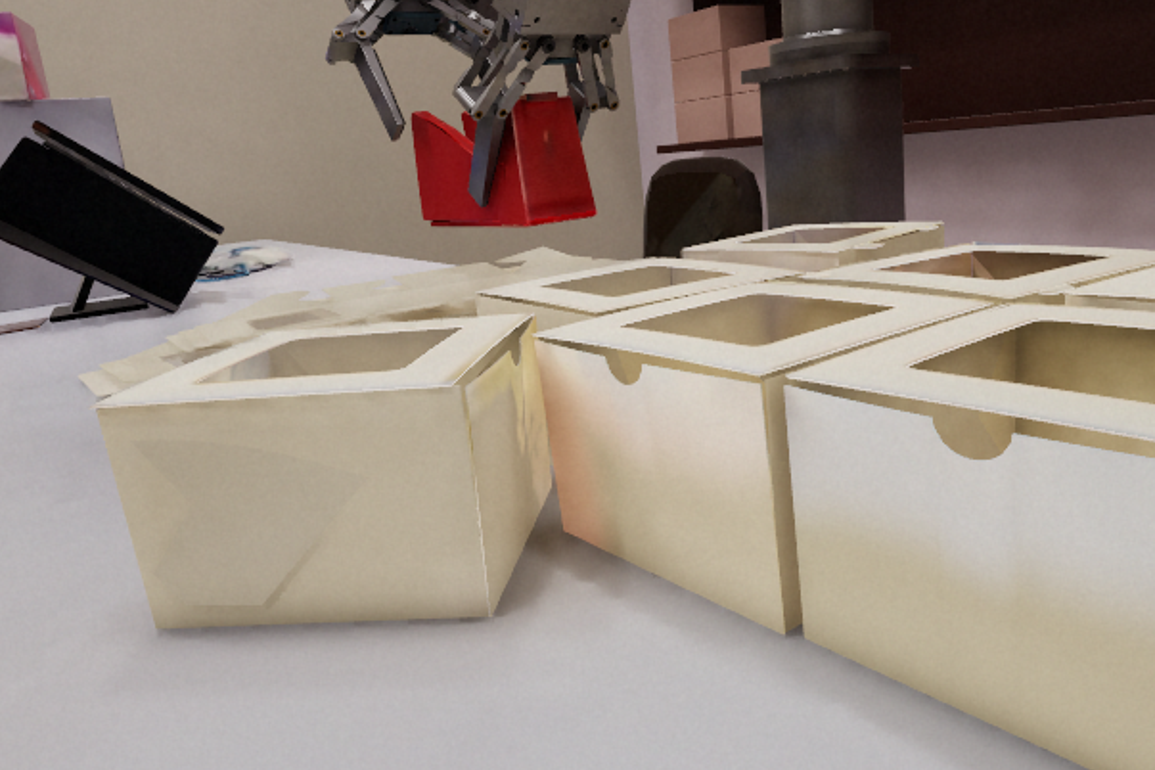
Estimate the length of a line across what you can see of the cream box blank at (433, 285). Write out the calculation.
True size ≈ 43.9 cm
Edge pixels: (195, 328), (591, 258)
Size in the image = √((591 − 195)² + (328 − 258)²) = 402 px
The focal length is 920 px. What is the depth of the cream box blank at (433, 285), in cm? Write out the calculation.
Depth = focal length × true size / size in the image = 920 × 43.9 / 402 = 100.5 cm
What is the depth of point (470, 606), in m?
0.327
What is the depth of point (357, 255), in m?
1.820
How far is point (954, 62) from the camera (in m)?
2.131
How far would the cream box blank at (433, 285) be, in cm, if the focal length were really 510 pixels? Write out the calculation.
Depth = focal length × true size / size in the image = 510 × 43.9 / 402 = 55.7 cm
